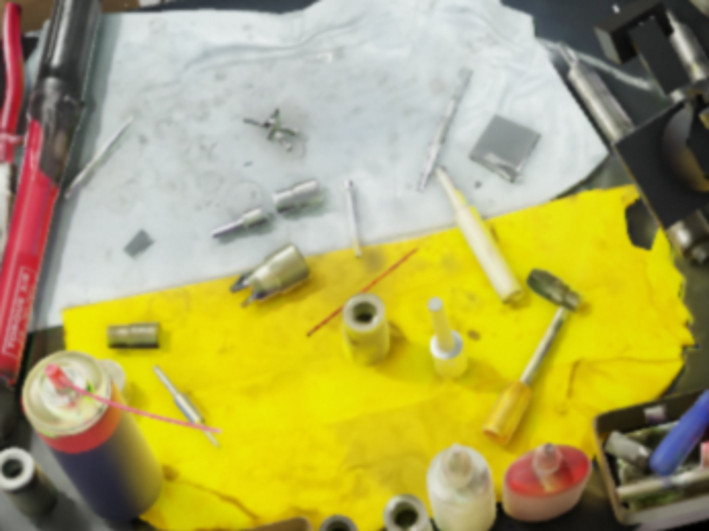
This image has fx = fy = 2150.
**Question:** Measure the straight-line distance from the blue screwdriver near (669, 456) to the pale grey cloth near (376, 46). Answer in metres. Leave out the unit.
**Answer:** 0.40

**Question:** what's the real distance the stepped metal rod near (603, 113) to the spot at (261, 27)
Answer in metres. Leave out the unit.
**Answer:** 0.27

**Question:** How far away from the viewer does the blue screwdriver near (669, 456) sit? Answer in metres. Leave out the unit.
**Answer:** 1.43

**Question:** Depth to the stepped metal rod near (603, 113), please. Answer in metres. Leave out the unit.
**Answer:** 1.57

